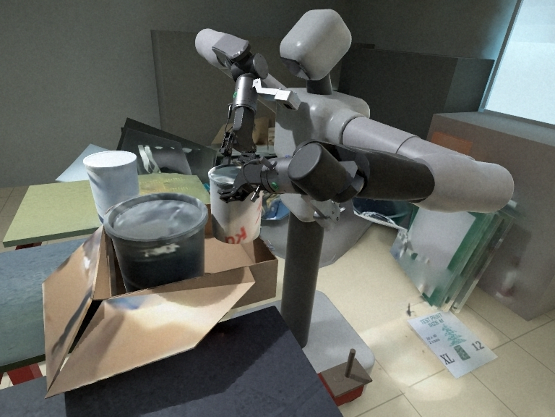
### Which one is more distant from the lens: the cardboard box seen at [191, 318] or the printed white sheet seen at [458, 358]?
the printed white sheet

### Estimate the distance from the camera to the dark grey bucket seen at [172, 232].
Close to 61.7 centimetres.

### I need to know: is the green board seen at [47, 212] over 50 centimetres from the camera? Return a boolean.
True

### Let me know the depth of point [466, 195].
Approximately 50.0 centimetres.

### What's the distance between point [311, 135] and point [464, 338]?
That's roughly 160.0 centimetres.

